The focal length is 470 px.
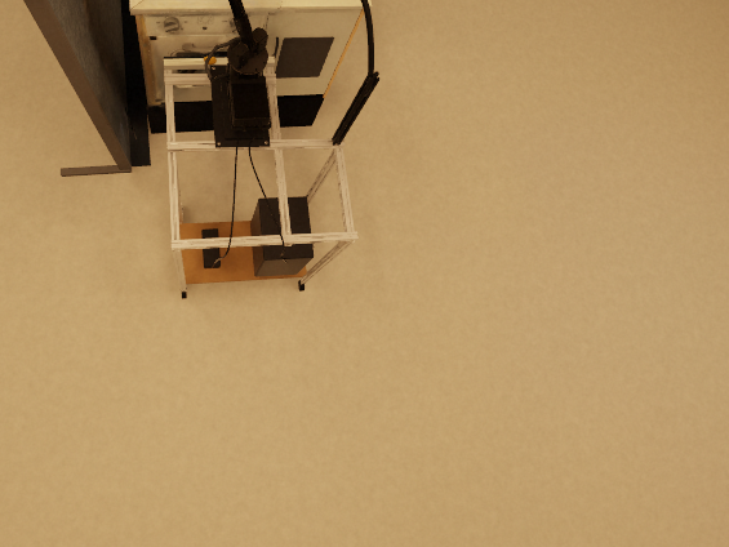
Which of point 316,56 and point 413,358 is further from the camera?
point 413,358

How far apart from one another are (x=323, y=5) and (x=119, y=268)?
1103 millimetres

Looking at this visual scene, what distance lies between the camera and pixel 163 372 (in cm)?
155.9

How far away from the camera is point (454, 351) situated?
195.1 centimetres

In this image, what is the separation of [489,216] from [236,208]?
41.92 inches

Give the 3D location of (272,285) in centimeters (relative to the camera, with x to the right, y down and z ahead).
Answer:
(-35.3, 4.6, 175.8)

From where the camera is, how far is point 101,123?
1303 millimetres

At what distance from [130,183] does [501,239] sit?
152.4 centimetres

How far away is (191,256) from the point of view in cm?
159.8

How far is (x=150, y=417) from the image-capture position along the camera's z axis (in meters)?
1.517

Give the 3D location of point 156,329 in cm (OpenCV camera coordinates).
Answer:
(-74.4, 20.4, 157.9)

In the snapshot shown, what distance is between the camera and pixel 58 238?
151.8 centimetres

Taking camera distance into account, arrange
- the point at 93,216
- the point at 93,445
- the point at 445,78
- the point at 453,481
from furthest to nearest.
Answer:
the point at 445,78 → the point at 453,481 → the point at 93,216 → the point at 93,445

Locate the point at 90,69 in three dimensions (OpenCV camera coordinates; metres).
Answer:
(-0.765, -0.580, 1.171)

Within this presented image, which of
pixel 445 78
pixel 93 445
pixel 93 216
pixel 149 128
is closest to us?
pixel 93 445

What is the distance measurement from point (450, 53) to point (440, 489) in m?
1.841

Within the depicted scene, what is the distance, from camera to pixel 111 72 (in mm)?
1452

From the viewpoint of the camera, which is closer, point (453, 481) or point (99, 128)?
point (99, 128)

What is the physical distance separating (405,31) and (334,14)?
3.239 feet

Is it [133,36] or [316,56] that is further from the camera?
[133,36]

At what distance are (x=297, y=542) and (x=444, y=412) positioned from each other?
70.0cm

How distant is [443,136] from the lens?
215.1 cm

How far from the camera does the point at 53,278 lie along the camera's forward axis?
1487 millimetres
